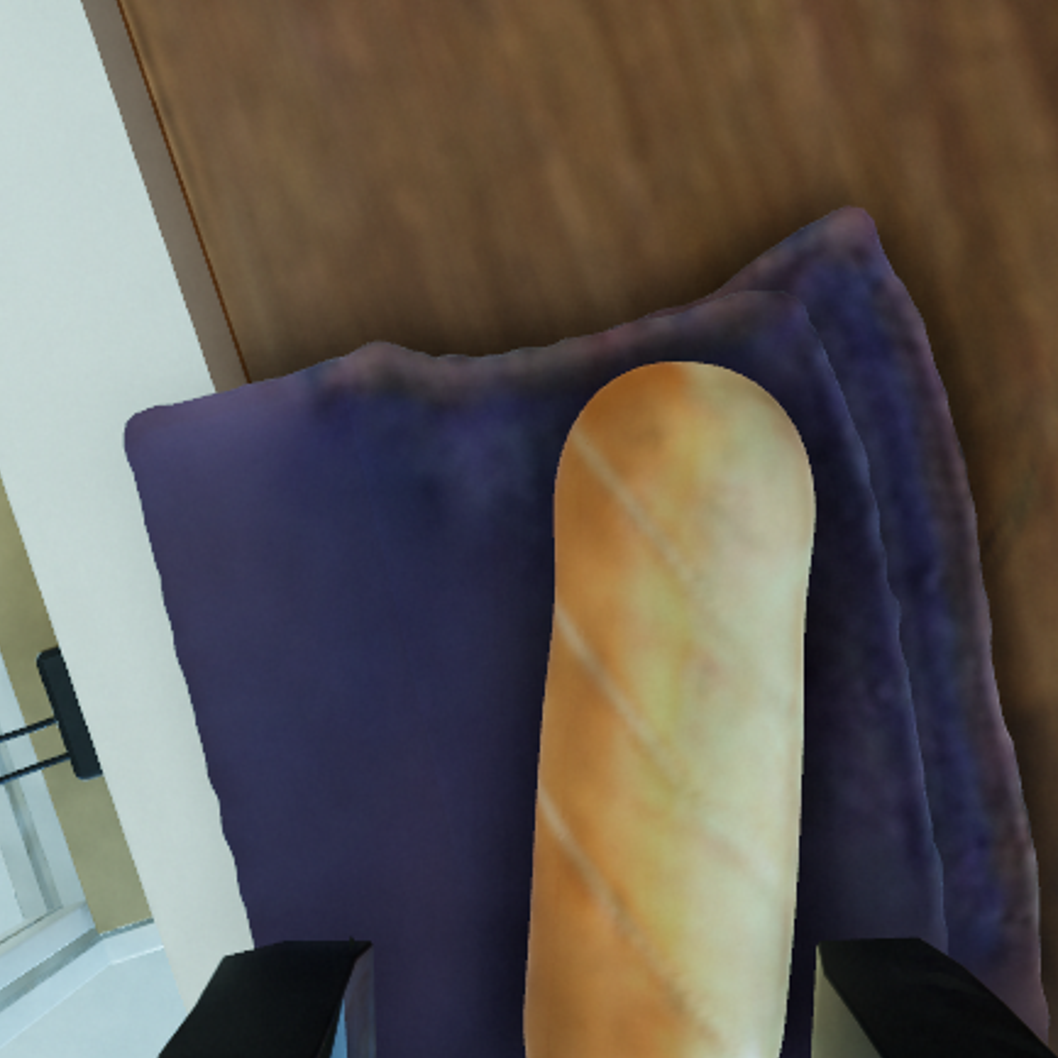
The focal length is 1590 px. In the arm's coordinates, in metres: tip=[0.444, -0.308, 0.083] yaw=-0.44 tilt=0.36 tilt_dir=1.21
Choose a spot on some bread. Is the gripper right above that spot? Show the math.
Bread: at (675, 514)
Going straight down, the gripper lands at: (589, 990)
Error right in the picture ≈ 0.010 m
Error up in the picture ≈ 0.057 m
Picture right, in the arm's axes = (cos(yaw), sin(yaw)) = (cos(-0.44), sin(-0.44)) = (0.905, -0.426)
Picture up, in the arm's axes = (-sin(yaw), cos(yaw)) = (0.426, 0.905)
Move = error right × picture right + error up × picture up = 0.010 × (0.905, -0.426) + 0.057 × (0.426, 0.905) = (0.033, 0.047) m
Goal = tip + move = (0.444, -0.308) + (0.033, 0.047) = (0.477, -0.261) m
Length of the move = √(0.033² + 0.047²) = 0.057 m
Lined up (within 0.02 m)? 0.057 ≥ 0.02, so no
